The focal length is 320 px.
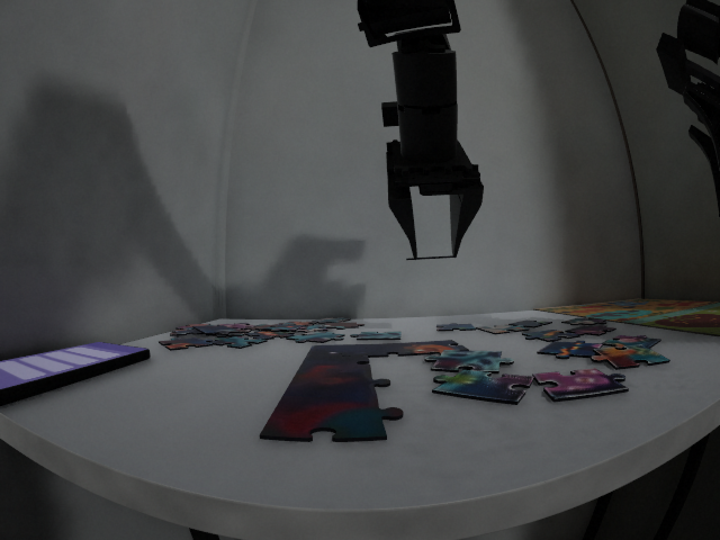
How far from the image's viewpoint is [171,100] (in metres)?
0.334

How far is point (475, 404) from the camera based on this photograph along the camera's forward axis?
13.6 centimetres

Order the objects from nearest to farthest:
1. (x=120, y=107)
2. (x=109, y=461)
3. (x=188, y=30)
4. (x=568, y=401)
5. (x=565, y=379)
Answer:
(x=109, y=461), (x=568, y=401), (x=565, y=379), (x=120, y=107), (x=188, y=30)

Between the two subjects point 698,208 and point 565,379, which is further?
point 698,208

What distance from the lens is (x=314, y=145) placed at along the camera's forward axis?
529mm

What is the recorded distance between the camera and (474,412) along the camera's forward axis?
0.127 meters

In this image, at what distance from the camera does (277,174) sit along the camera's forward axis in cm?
52.7

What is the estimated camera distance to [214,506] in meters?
0.067

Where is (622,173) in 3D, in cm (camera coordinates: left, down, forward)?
(-60.7, -22.2, 53.2)

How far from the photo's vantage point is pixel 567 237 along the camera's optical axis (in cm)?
52.5

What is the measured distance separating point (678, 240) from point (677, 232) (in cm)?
1.6

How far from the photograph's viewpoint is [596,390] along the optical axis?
0.119 metres

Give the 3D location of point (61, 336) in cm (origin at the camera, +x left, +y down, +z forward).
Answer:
(24.8, 5.6, 17.6)

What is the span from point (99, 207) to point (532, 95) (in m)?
0.761

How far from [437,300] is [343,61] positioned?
0.495 m

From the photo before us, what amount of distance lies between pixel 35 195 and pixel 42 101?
0.252 ft

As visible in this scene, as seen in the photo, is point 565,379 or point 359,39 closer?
point 565,379
